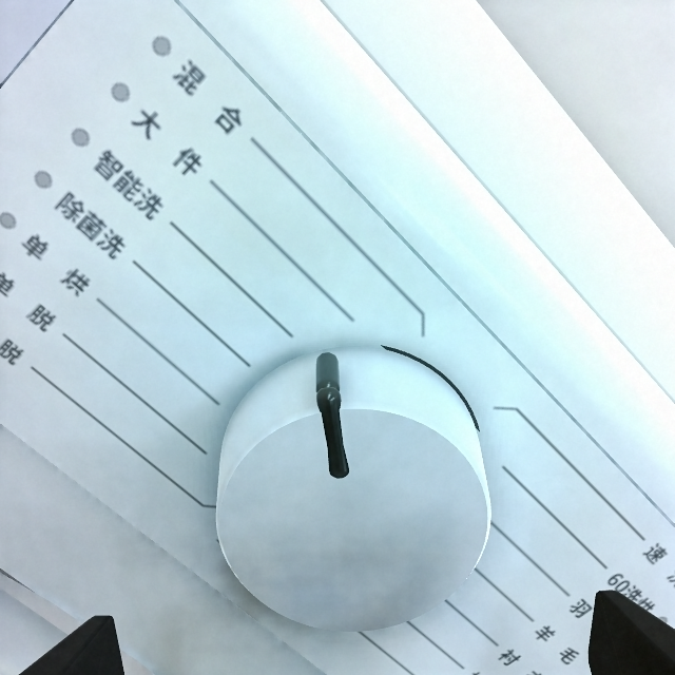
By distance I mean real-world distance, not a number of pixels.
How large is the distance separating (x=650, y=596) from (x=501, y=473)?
0.050m

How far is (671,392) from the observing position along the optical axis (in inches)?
6.98

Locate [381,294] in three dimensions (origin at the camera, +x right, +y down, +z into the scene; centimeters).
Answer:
(0.8, -0.8, 13.4)

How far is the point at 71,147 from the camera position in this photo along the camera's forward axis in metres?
0.122

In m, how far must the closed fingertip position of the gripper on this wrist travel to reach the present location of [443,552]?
0.028

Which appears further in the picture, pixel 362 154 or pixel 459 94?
pixel 459 94

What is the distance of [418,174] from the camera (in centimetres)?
13.0

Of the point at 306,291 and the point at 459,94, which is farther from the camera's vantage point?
the point at 459,94

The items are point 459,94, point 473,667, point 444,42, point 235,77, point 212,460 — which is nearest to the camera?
point 235,77

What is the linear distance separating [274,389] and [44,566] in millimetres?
80

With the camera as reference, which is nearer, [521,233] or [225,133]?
[225,133]

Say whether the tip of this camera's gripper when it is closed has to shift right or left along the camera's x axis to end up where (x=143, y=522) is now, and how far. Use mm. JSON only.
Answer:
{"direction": "left", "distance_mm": 45}

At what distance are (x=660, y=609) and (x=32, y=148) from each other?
0.167m

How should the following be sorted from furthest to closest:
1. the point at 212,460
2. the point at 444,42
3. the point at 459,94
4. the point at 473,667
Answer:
the point at 444,42 → the point at 459,94 → the point at 473,667 → the point at 212,460

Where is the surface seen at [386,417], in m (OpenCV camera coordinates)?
(0.008, 0.014, 0.119)

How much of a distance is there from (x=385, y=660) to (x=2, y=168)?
0.137m

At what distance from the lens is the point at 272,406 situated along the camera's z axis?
0.126 m

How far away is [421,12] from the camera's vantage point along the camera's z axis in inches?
9.54

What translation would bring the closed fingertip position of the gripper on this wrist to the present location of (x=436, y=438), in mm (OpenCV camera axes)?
(15, -29, 13)

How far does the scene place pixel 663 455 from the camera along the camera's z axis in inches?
5.94

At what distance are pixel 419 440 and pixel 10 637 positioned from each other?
0.512 feet

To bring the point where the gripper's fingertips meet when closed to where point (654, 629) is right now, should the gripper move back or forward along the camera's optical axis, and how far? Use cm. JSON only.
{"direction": "back", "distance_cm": 1.9}

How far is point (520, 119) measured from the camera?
27.8 centimetres

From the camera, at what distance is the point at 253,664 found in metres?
0.173

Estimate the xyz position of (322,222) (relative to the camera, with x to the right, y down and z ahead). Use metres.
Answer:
(-0.003, -0.021, 0.129)

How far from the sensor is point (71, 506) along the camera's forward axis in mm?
155

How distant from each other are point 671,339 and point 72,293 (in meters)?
0.194
